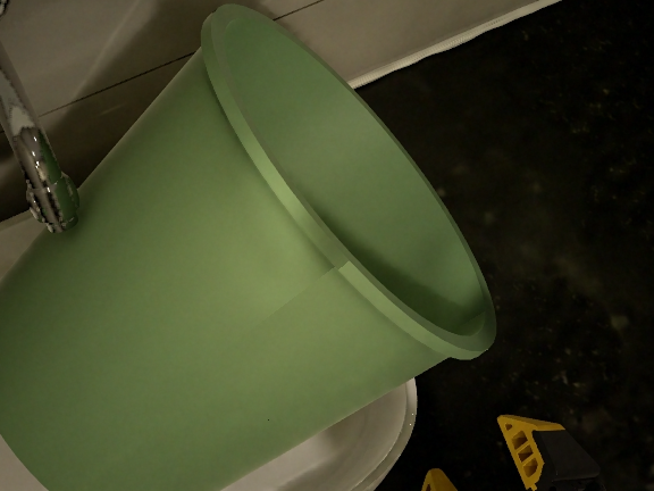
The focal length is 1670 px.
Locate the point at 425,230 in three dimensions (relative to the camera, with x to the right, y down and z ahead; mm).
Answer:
(77, -12, 1321)

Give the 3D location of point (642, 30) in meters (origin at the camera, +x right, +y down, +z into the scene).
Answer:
(0.299, -0.204, 1.597)

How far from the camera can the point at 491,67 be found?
157.3 centimetres

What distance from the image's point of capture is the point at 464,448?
1.411m

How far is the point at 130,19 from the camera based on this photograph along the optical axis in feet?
4.244

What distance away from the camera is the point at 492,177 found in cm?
152.3

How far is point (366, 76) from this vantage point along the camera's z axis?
5.110 feet

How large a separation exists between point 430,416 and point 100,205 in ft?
1.317

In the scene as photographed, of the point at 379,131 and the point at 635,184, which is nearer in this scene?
the point at 379,131

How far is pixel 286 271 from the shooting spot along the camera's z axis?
3.531 feet

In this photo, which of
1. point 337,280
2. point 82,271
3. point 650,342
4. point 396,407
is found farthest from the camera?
point 650,342

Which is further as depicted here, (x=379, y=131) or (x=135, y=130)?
(x=379, y=131)

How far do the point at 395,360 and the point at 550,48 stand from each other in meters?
0.549

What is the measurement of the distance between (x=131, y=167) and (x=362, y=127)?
251 mm

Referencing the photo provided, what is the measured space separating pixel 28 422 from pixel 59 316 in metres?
0.080

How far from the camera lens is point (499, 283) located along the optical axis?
147.7 centimetres

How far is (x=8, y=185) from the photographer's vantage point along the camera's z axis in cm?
142.0
